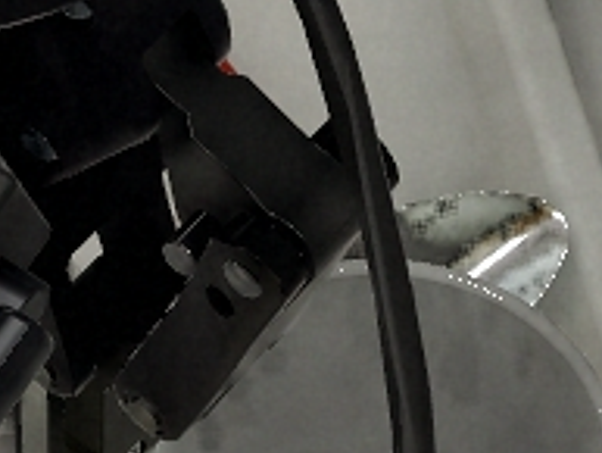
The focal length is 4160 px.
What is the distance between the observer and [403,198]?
84.5 cm

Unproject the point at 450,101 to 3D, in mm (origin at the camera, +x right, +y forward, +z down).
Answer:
(31, 859, -26)

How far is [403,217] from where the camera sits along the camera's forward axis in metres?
0.826

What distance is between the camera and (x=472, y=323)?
28.42 inches

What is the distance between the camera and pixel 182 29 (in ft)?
1.692

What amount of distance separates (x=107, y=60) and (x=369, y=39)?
0.367m

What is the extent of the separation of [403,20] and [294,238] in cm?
36.5

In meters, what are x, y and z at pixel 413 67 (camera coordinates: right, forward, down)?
(0.023, 0.866, -0.033)

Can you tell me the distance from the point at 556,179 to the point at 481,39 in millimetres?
45

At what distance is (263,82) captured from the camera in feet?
2.831

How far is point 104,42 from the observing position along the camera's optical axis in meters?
0.503

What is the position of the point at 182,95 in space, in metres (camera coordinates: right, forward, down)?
(-0.015, 0.514, -0.016)

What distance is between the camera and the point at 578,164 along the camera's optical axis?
32.30 inches

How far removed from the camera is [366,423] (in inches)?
29.67

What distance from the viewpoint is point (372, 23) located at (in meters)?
0.872
